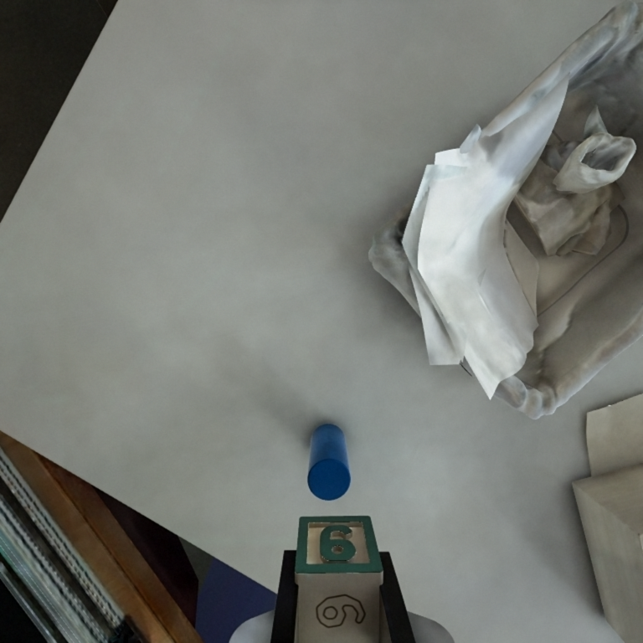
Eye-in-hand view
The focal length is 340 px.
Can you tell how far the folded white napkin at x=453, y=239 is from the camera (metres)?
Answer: about 0.189 metres
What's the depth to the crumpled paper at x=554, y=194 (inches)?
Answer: about 9.0 inches
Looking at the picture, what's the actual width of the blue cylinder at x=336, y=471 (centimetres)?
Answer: about 2.7 centimetres
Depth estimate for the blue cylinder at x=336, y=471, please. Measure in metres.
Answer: about 0.227 metres
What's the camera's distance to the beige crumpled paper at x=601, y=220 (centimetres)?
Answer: about 23.8 centimetres
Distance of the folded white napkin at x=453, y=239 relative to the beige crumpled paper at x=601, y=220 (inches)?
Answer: about 5.2 inches
